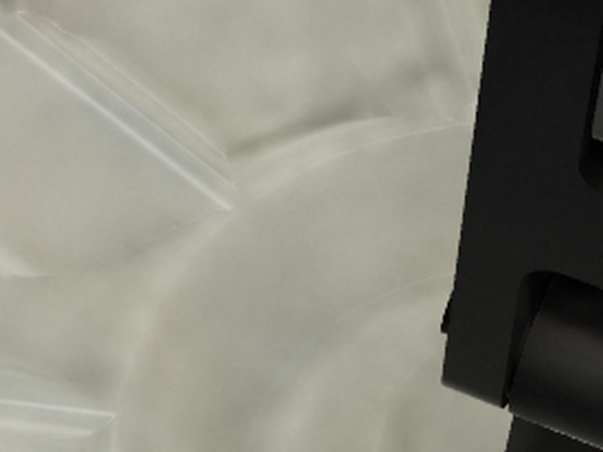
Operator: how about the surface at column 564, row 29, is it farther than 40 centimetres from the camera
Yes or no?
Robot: No
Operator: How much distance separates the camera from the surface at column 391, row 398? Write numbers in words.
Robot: Thirty-eight centimetres
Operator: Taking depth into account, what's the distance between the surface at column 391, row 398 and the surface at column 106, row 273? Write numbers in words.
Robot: Three centimetres
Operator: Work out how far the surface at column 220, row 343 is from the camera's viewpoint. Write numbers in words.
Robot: Thirty-nine centimetres
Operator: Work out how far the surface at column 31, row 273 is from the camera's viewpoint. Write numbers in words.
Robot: Forty centimetres
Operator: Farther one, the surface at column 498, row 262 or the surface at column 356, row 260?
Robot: The surface at column 356, row 260
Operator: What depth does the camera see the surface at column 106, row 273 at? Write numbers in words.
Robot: Thirty-nine centimetres
